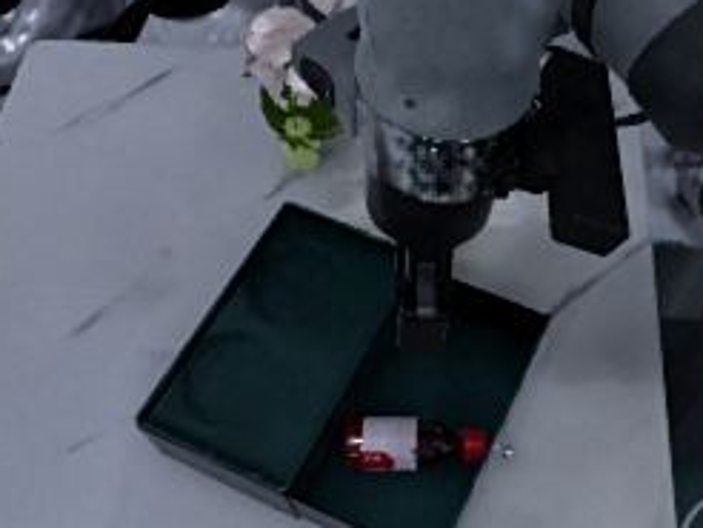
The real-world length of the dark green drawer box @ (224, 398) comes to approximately 0.25 meters.
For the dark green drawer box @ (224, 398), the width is 0.14 meters.
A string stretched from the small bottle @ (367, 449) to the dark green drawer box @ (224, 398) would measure 0.12 meters.
